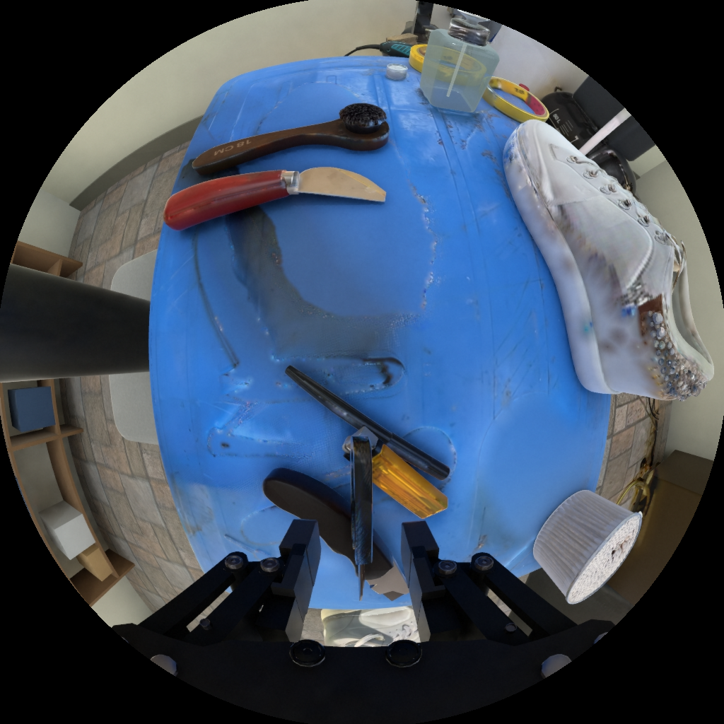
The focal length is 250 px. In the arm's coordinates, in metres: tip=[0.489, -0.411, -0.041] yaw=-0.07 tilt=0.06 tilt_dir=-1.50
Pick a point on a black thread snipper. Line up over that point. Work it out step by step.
Black thread snipper: at (358, 477)
Where the gripper would land: (360, 485)
Error right in the image ≈ -0.001 m
Error up in the image ≈ 0.004 m
Image right, in the arm's axes = (cos(yaw), sin(yaw)) = (cos(-0.07), sin(-0.07)) = (0.998, -0.070)
Image up, in the arm's axes = (-sin(yaw), cos(yaw)) = (0.070, 0.998)
Move = error right * image right + error up * image up = -0.001 * (0.998, -0.070) + 0.004 * (0.070, 0.998) = (-0.001, 0.004) m
New position = tip + move = (0.489, -0.411) + (-0.001, 0.004) = (0.488, -0.407) m
Distance to move = sqrt((-0.001)^2 + 0.004^2) = 0.004 m
Lined up before the move (within 0.02 m)? 0.004 < 0.02, so yes
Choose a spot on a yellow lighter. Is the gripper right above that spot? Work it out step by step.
Yellow lighter: at (390, 464)
Where the gripper would land: (360, 485)
Error right in the image ≈ 0.018 m
Error up in the image ≈ 0.002 m
Image right, in the arm's axes = (cos(yaw), sin(yaw)) = (cos(-0.07), sin(-0.07)) = (0.998, -0.070)
Image up, in the arm's axes = (-sin(yaw), cos(yaw)) = (0.070, 0.998)
Move = error right * image right + error up * image up = 0.018 * (0.998, -0.070) + 0.002 * (0.070, 0.998) = (0.018, 0.001) m
New position = tip + move = (0.489, -0.411) + (0.018, 0.001) = (0.507, -0.410) m
Distance to move = sqrt(0.018^2 + 0.001^2) = 0.018 m
Lined up (within 0.02 m)? 0.018 < 0.02, so yes
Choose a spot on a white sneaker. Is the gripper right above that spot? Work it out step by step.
White sneaker: at (596, 283)
Where the gripper would land: (360, 485)
Error right in the image ≈ 0.163 m
Error up in the image ≈ 0.117 m
Image right, in the arm's axes = (cos(yaw), sin(yaw)) = (cos(-0.07), sin(-0.07)) = (0.998, -0.070)
Image up, in the arm's axes = (-sin(yaw), cos(yaw)) = (0.070, 0.998)
Move = error right * image right + error up * image up = 0.163 * (0.998, -0.070) + 0.117 * (0.070, 0.998) = (0.171, 0.105) m
New position = tip + move = (0.489, -0.411) + (0.171, 0.105) = (0.660, -0.306) m
Distance to move = sqrt(0.171^2 + 0.105^2) = 0.201 m
Lined up (within 0.02 m)? 0.201 >= 0.02, so no
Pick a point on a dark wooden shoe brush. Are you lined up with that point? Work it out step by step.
Dark wooden shoe brush: at (358, 136)
Where the gripper would land: (360, 485)
Error right in the image ≈ -0.002 m
Error up in the image ≈ 0.236 m
Image right, in the arm's axes = (cos(yaw), sin(yaw)) = (cos(-0.07), sin(-0.07)) = (0.998, -0.070)
Image up, in the arm's axes = (-sin(yaw), cos(yaw)) = (0.070, 0.998)
Move = error right * image right + error up * image up = -0.002 * (0.998, -0.070) + 0.236 * (0.070, 0.998) = (0.015, 0.236) m
New position = tip + move = (0.489, -0.411) + (0.015, 0.236) = (0.504, -0.175) m
Distance to move = sqrt(0.015^2 + 0.236^2) = 0.236 m
Lined up (within 0.02 m)? 0.236 >= 0.02, so no
